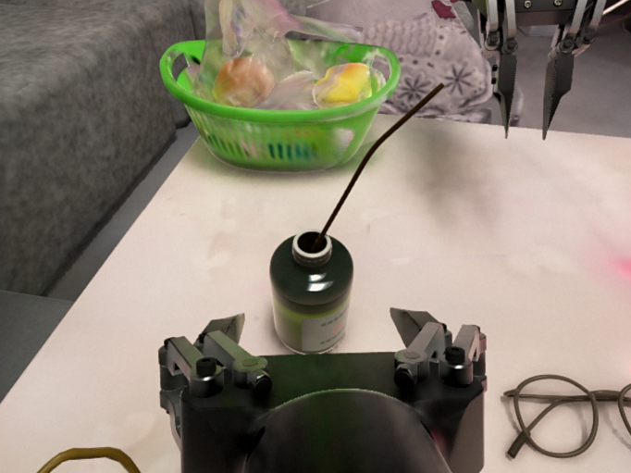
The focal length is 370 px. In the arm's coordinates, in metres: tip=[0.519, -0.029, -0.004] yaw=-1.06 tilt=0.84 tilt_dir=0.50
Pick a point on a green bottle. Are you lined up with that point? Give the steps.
Green bottle: pixel (318, 324)
Where the gripper would land if it went straight down: (315, 364)
Error right in the picture ≈ 0.001 m
Error up in the picture ≈ 0.006 m
Picture right, in the arm's axes = (cos(yaw), sin(yaw)) = (cos(-1.06), sin(-1.06)) = (0.489, -0.872)
Picture up, in the arm's axes = (-sin(yaw), cos(yaw)) = (0.872, 0.489)
Move = error right × picture right + error up × picture up = 0.001 × (0.489, -0.872) + 0.006 × (0.872, 0.489) = (0.006, 0.002) m
Target = tip + move = (0.519, -0.029) + (0.006, 0.002) = (0.525, -0.027) m
Distance to move = √(0.006² + 0.002²) = 0.006 m
Lined up (within 0.02 m)? 0.006 < 0.02, so yes
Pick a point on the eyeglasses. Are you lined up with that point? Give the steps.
Eyeglasses: pixel (524, 434)
Where the gripper would land if it went straight down: (315, 364)
Error right in the picture ≈ 0.136 m
Error up in the picture ≈ -0.053 m
Picture right, in the arm's axes = (cos(yaw), sin(yaw)) = (cos(-1.06), sin(-1.06)) = (0.489, -0.872)
Picture up, in the arm's axes = (-sin(yaw), cos(yaw)) = (0.872, 0.489)
Move = error right × picture right + error up × picture up = 0.136 × (0.489, -0.872) + (-0.053) × (0.872, 0.489) = (0.020, -0.145) m
Target = tip + move = (0.519, -0.029) + (0.020, -0.145) = (0.539, -0.174) m
Distance to move = √(0.020² + (-0.145)²) = 0.146 m
Lined up (within 0.02 m)? 0.146 ≥ 0.02, so no
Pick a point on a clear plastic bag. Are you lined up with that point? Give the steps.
Clear plastic bag: pixel (241, 16)
Where the gripper would land if it went straight down: (315, 364)
Error right in the picture ≈ -0.057 m
Error up in the picture ≈ 0.213 m
Picture right, in the arm's axes = (cos(yaw), sin(yaw)) = (cos(-1.06), sin(-1.06)) = (0.489, -0.872)
Picture up, in the arm's axes = (-sin(yaw), cos(yaw)) = (0.872, 0.489)
Move = error right × picture right + error up × picture up = -0.057 × (0.489, -0.872) + 0.213 × (0.872, 0.489) = (0.158, 0.154) m
Target = tip + move = (0.519, -0.029) + (0.158, 0.154) = (0.677, 0.125) m
Distance to move = √(0.158² + 0.154²) = 0.221 m
Lined up (within 0.02 m)? 0.221 ≥ 0.02, so no
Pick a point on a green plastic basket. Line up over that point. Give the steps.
Green plastic basket: pixel (273, 130)
Where the gripper would land if it went straight down: (315, 364)
Error right in the picture ≈ -0.037 m
Error up in the picture ≈ 0.222 m
Picture right, in the arm's axes = (cos(yaw), sin(yaw)) = (cos(-1.06), sin(-1.06)) = (0.489, -0.872)
Picture up, in the arm's axes = (-sin(yaw), cos(yaw)) = (0.872, 0.489)
Move = error right × picture right + error up × picture up = -0.037 × (0.489, -0.872) + 0.222 × (0.872, 0.489) = (0.175, 0.141) m
Target = tip + move = (0.519, -0.029) + (0.175, 0.141) = (0.694, 0.112) m
Distance to move = √(0.175² + 0.141²) = 0.225 m
Lined up to begin with (within 0.02 m)? 0.225 ≥ 0.02, so no
